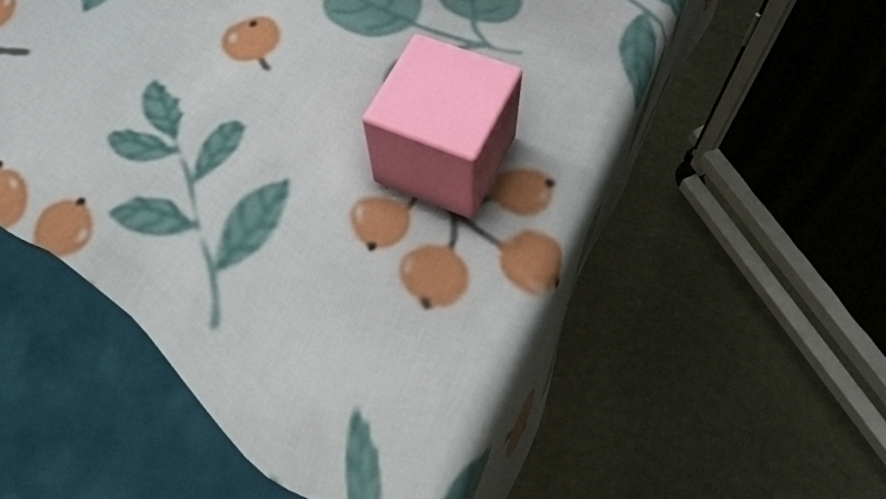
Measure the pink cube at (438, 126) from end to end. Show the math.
Physical size: about 4.5 cm
Edges: (411, 196), (468, 50)
Apparent size = sqrt((468 - 411)^2 + (196 - 50)^2) = 157 px
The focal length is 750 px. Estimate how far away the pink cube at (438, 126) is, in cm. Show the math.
Depth = focal length * physical size / apparent size = 750 * 4.5 / 157 = 21.5 cm
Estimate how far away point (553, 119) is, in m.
0.24
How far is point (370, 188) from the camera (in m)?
0.23
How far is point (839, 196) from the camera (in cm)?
78.1
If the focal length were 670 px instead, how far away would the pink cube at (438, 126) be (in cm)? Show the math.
Depth = focal length * physical size / apparent size = 670 * 4.5 / 157 = 19.2 cm
